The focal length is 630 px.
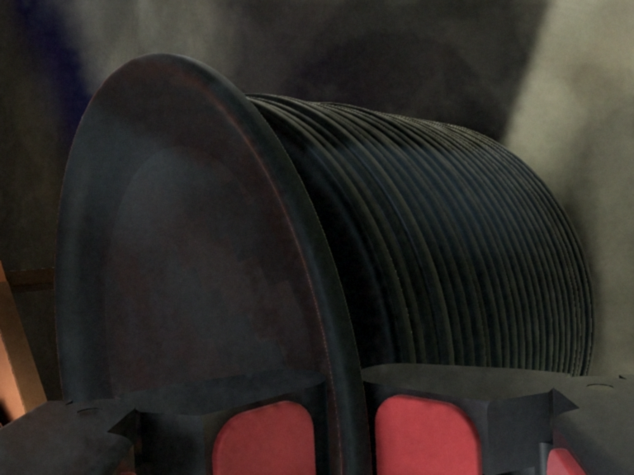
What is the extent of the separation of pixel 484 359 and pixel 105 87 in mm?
202

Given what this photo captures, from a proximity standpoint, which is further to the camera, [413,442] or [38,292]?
[38,292]

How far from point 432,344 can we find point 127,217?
161 millimetres

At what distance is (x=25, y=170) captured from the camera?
930mm

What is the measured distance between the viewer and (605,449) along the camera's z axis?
10.9cm

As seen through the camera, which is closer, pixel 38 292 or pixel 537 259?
pixel 537 259

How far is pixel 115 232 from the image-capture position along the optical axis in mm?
325

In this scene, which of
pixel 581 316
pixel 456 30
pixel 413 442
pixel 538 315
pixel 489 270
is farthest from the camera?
pixel 456 30

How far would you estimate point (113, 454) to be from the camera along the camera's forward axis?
0.120 meters

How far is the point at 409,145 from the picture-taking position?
1.015ft

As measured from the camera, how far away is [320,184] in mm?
265

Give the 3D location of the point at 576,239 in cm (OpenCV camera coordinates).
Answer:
(15.3, 0.1, 37.0)

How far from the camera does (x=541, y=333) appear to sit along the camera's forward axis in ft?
1.024

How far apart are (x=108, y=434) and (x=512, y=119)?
0.351 m

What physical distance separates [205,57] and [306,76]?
0.145 metres

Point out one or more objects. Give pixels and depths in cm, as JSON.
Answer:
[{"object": "black ridged cylinder", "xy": [389, 218], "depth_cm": 25.5}]

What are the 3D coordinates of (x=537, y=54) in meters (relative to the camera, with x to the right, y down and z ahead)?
(0.140, -0.117, 0.400)

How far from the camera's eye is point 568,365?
34.3 cm
